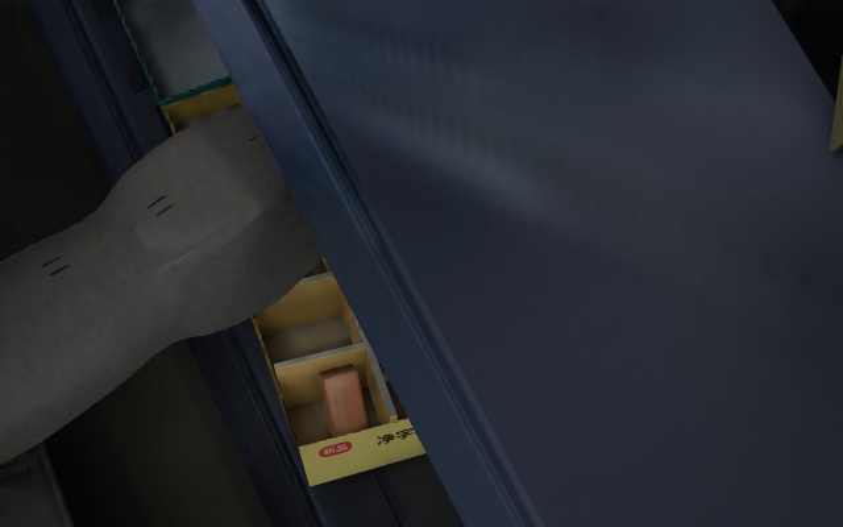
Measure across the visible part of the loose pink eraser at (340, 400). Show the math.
True size ≈ 2.6 cm
Opposite edges: (324, 404), (362, 396)
Apparent size = √((362 - 324)² + (404 - 396)²) = 39 px
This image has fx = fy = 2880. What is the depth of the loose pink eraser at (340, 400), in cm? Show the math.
Depth = focal length · true size / apparent size = 2880 · 2.6 / 39 = 192.0 cm
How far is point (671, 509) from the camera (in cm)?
160.7
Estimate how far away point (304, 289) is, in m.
1.958
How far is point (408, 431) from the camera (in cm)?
193.4
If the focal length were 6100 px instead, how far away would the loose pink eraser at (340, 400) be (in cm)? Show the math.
Depth = focal length · true size / apparent size = 6100 · 2.6 / 39 = 406.7 cm
